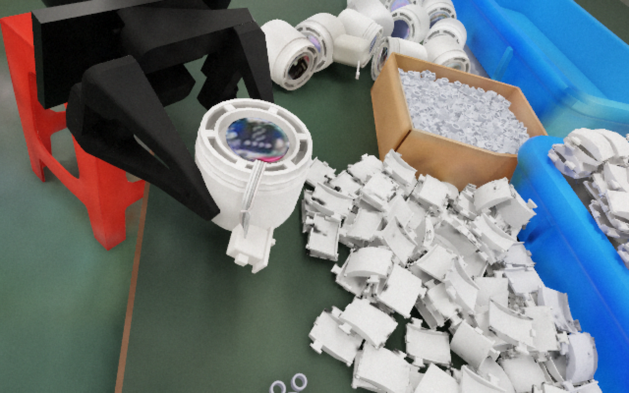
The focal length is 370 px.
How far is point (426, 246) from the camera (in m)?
0.263
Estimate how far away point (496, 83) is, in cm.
41.5
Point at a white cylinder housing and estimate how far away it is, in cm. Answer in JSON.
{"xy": [243, 143], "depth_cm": 16.7}
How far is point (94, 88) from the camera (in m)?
0.144
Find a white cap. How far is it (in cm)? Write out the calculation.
Position in the image: (334, 203)
Edge pixels: (313, 193), (351, 209)
Span in the image = sqrt((351 - 313)^2 + (209 - 193)^2) = 41 px
Actual span ≈ 3.1 cm
Distance from the camera = focal length * actual span / span in the image = 370 * 3.1 / 41 = 28.0 cm
